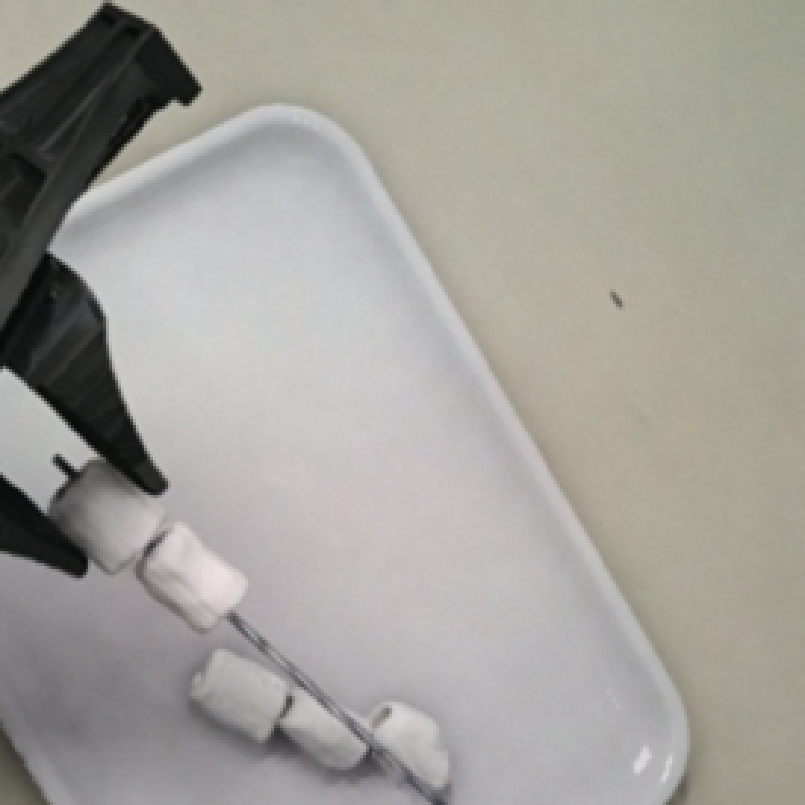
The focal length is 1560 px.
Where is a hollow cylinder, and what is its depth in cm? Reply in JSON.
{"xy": [110, 541], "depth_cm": 37.3}
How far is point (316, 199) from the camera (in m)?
0.50
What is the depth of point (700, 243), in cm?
54.4
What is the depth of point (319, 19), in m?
0.51
